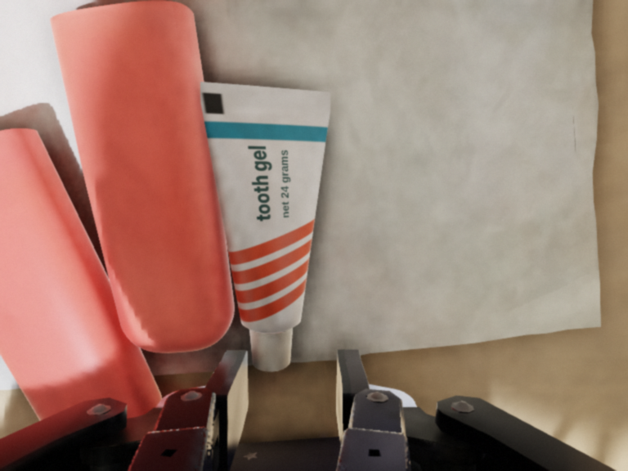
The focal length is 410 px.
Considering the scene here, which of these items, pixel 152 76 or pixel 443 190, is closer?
pixel 152 76

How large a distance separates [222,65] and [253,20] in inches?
0.67

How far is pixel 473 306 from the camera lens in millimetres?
149

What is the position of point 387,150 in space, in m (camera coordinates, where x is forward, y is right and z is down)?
(0.139, 0.025, -0.029)

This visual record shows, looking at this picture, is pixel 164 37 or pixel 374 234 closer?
pixel 164 37

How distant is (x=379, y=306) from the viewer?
14.9cm

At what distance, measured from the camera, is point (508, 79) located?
0.135m

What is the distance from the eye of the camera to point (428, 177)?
0.463 ft

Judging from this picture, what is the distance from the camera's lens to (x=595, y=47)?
0.135m

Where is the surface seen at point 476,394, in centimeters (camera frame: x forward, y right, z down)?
(15.8, 6.4, 6.2)

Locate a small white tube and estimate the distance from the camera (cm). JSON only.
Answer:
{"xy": [271, 236], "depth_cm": 12.6}

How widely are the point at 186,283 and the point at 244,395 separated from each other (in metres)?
0.042

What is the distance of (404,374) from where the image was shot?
6.17 inches

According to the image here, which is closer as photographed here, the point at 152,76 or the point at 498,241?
the point at 152,76

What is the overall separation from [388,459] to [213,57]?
12.5 centimetres

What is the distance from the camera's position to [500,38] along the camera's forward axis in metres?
0.132

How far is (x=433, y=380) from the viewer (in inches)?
6.19

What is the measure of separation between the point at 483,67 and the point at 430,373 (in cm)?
11.2
